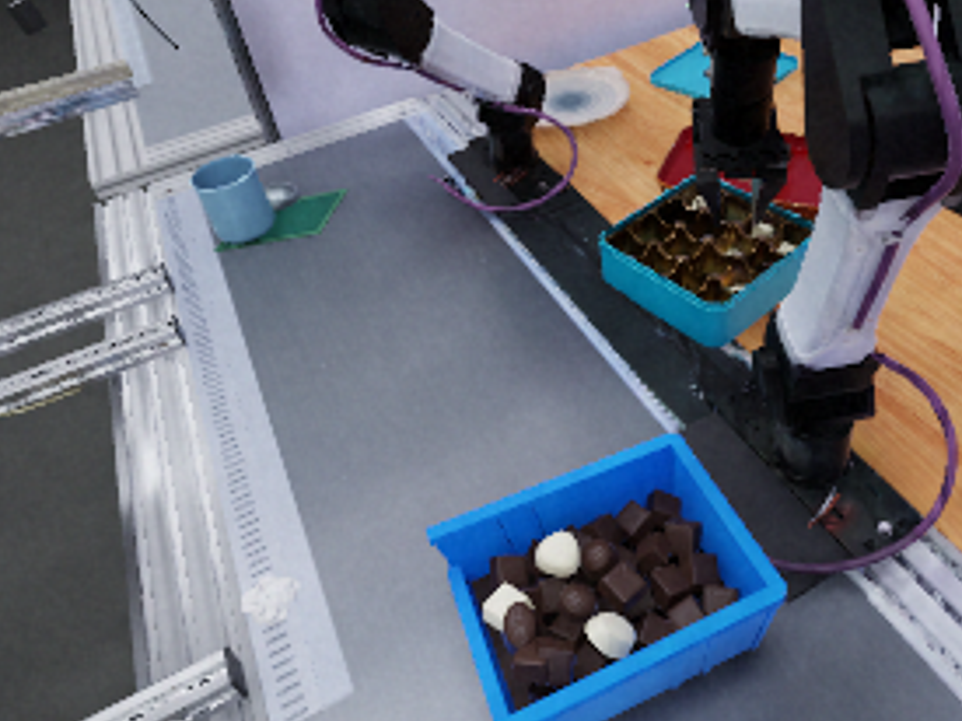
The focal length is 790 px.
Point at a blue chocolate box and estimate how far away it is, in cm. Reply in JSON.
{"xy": [743, 309], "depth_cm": 81.9}
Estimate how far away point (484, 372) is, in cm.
83.4
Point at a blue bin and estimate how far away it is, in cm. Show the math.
Position in the image: (526, 516)
Edge pixels: (468, 647), (749, 535)
Span in the image = √((749 − 468)² + (647 − 535)²) = 302 px
Real span ≈ 21.0 cm
Depth = focal length × real span ÷ span in the image = 790 × 21.0 ÷ 302 = 54.9 cm
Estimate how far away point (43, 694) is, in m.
1.402
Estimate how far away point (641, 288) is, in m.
0.870
